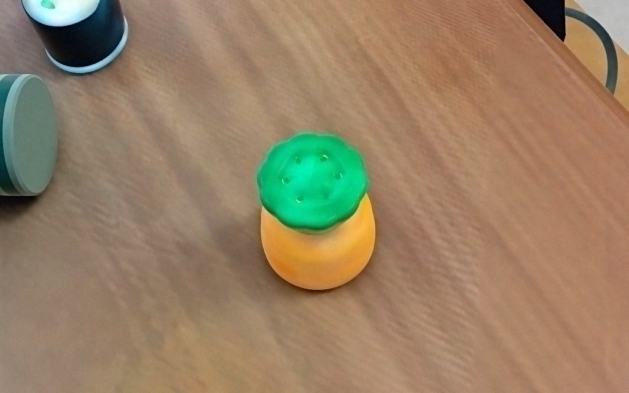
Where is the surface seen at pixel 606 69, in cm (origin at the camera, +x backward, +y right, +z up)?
(-100.7, 33.7, 14.6)

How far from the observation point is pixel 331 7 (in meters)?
0.337

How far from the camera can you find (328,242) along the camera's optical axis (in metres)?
0.259

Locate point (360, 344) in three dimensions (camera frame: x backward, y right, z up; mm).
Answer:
(-268, 14, -46)

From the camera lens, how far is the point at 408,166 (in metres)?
0.299

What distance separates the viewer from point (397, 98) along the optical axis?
31.3 centimetres

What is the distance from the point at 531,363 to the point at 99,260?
141 mm

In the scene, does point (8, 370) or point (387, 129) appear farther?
point (387, 129)

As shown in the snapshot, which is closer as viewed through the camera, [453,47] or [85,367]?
[85,367]

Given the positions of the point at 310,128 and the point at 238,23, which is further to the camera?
the point at 238,23

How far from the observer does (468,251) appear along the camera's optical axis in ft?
0.924

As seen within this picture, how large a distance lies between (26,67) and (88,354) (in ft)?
0.394

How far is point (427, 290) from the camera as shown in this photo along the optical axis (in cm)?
27.6

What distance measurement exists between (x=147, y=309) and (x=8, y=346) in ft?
0.146

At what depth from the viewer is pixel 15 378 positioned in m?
0.268

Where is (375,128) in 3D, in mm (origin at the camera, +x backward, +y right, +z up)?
(-307, 21, 24)

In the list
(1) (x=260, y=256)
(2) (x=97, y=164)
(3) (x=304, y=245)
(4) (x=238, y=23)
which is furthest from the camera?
(4) (x=238, y=23)

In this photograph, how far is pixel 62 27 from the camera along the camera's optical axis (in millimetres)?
303

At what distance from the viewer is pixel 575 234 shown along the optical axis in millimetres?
283

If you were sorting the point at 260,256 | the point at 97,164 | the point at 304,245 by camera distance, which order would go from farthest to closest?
the point at 97,164 → the point at 260,256 → the point at 304,245

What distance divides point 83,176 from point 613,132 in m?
0.184

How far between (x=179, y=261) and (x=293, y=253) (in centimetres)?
4.5

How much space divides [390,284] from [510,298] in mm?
38
